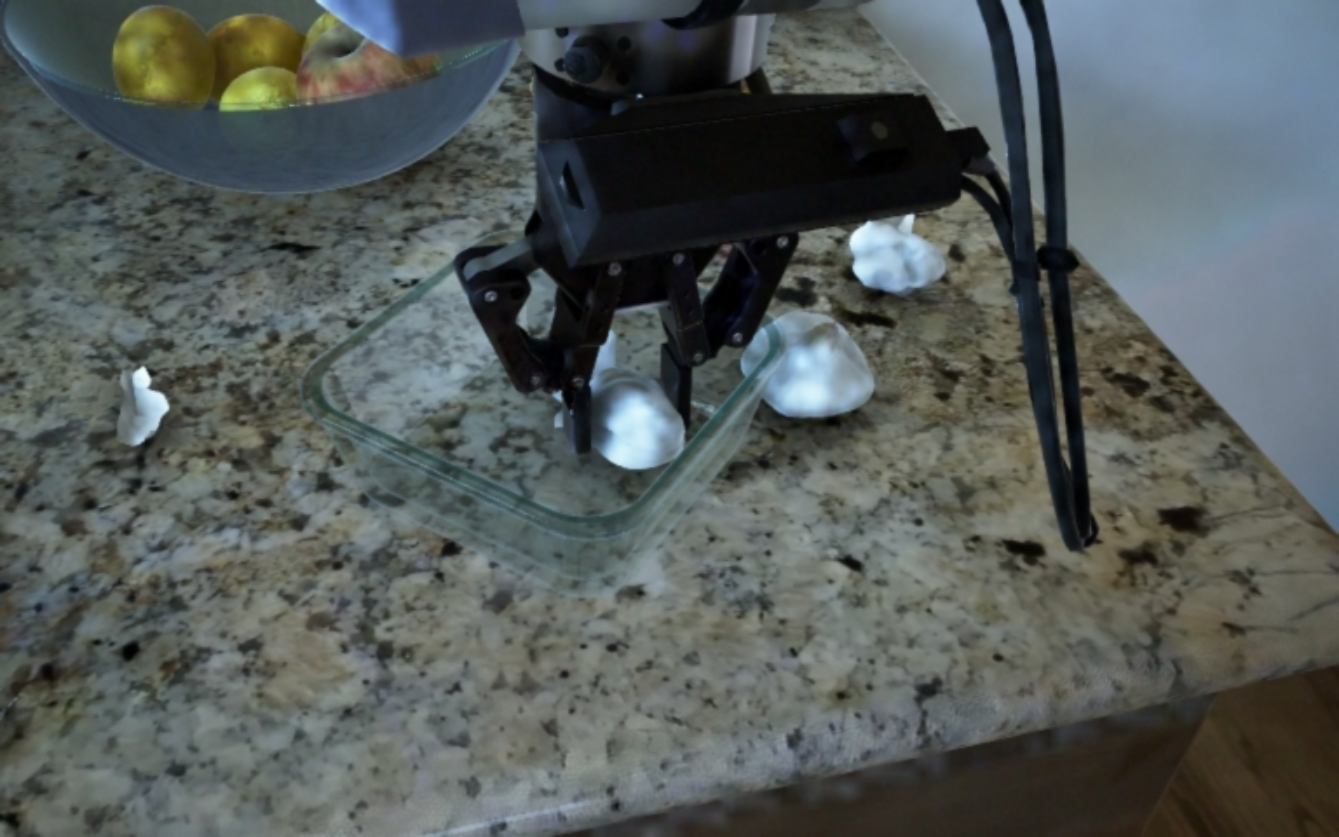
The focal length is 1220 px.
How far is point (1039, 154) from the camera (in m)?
1.14
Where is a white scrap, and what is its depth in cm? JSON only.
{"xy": [135, 394], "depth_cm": 57.0}
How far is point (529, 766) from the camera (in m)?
0.43
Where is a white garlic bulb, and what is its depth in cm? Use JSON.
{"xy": [881, 258], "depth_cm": 64.5}
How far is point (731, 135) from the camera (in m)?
0.37
